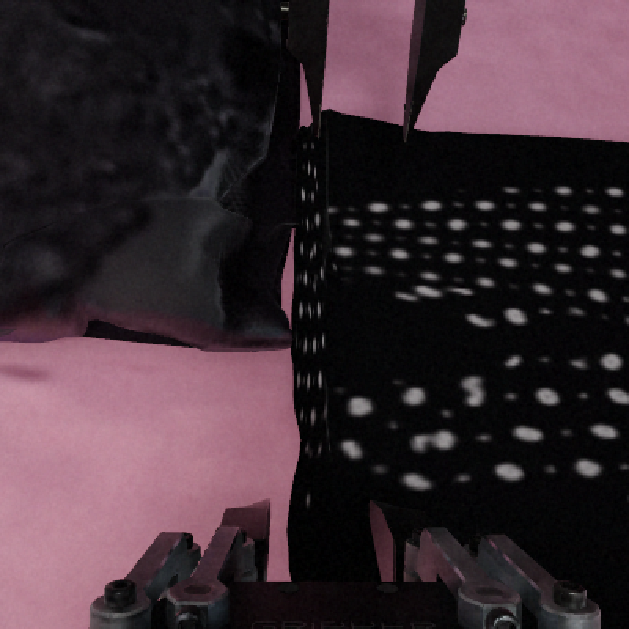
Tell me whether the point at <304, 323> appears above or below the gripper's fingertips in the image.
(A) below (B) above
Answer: (B)
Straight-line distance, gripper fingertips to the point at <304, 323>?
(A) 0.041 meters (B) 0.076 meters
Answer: (B)
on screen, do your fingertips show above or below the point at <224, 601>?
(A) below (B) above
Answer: (B)
